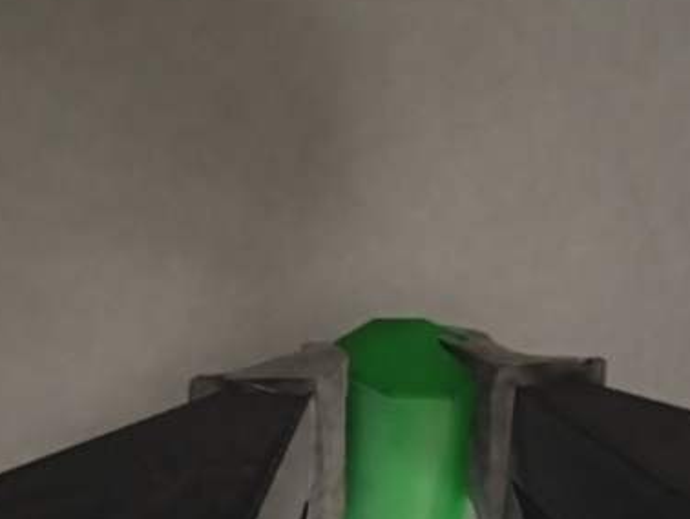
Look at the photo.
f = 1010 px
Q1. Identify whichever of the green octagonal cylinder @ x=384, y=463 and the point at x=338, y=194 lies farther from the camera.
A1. The point at x=338, y=194.

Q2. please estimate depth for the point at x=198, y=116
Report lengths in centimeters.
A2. 11.7 cm.

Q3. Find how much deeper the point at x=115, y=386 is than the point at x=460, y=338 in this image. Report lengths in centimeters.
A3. 2.1 cm.

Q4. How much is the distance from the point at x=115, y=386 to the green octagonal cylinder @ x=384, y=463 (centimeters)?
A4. 4.3 cm.

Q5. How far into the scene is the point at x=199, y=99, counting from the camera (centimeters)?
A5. 11.6 cm.

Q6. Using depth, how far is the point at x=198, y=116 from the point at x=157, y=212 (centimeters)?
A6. 1.3 cm.

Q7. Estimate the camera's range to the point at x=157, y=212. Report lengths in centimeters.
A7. 12.0 cm.

